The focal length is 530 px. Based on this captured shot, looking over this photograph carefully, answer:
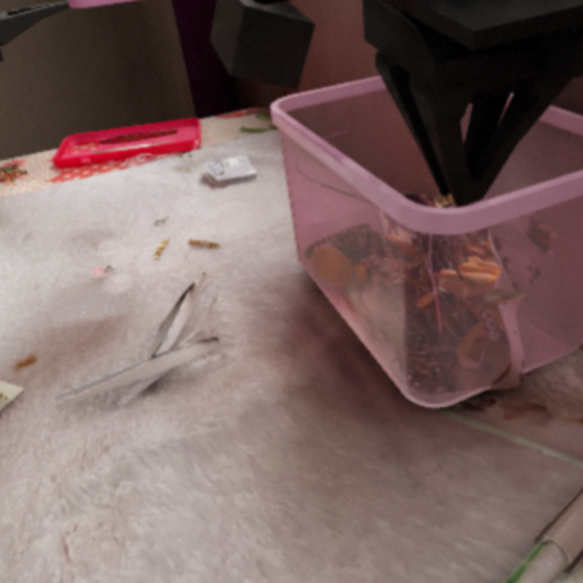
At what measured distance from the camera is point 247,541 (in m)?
0.211

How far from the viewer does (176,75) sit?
134.3cm

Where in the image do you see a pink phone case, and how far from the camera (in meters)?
[190,129], 0.610 meters

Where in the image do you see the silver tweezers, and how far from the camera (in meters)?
[133,369], 0.273 meters

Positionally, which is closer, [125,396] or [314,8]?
[125,396]

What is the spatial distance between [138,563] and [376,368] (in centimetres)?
13.6

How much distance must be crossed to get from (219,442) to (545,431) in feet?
0.475

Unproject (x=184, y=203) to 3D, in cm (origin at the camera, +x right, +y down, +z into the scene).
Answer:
(-9.1, -7.6, 45.7)

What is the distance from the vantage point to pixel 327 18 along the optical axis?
0.473 meters

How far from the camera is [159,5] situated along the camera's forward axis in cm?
126.9

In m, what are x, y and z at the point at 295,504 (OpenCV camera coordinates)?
(0.002, 0.085, 0.219)

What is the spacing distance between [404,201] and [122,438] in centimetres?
16.7

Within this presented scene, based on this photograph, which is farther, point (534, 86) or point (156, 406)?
point (156, 406)

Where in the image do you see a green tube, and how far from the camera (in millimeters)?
(533, 574), 176 millimeters

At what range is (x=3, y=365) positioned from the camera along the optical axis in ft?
1.027

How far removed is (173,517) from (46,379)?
123mm

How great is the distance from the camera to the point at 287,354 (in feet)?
0.952

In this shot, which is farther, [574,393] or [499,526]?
[574,393]

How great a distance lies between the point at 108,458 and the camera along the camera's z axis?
0.797 ft

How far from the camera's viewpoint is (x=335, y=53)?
0.481m
